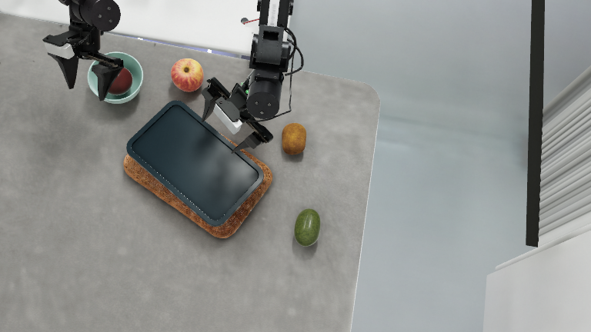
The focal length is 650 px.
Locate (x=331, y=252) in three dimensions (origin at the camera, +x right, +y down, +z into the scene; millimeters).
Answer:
(78, 190, 1415)

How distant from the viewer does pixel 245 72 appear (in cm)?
153.6

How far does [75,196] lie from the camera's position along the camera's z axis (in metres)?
1.399

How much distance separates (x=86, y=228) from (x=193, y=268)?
0.802 feet

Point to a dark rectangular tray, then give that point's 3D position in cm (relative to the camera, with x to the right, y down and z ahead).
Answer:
[192,164], at (-21.9, -0.2, 137.4)

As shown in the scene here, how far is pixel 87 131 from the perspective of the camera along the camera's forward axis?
145.0 cm

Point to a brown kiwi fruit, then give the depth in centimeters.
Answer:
[298, 137], 144.5 centimeters

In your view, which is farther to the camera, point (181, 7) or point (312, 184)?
point (181, 7)

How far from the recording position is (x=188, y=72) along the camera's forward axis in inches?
57.11

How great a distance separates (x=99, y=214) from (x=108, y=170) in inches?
4.02

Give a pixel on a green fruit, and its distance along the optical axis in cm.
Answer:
(307,228), 136.4 cm

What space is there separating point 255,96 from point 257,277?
427 mm

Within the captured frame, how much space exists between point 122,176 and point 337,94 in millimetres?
531

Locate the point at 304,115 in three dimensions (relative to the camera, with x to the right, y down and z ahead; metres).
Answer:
(0.021, -0.118, 1.514)

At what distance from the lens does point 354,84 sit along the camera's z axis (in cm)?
155.4

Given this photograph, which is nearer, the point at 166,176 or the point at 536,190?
the point at 166,176

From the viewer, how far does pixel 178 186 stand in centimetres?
135.5

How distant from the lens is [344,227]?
1.436 m

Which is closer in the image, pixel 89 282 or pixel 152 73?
pixel 89 282

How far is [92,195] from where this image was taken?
1.404 m
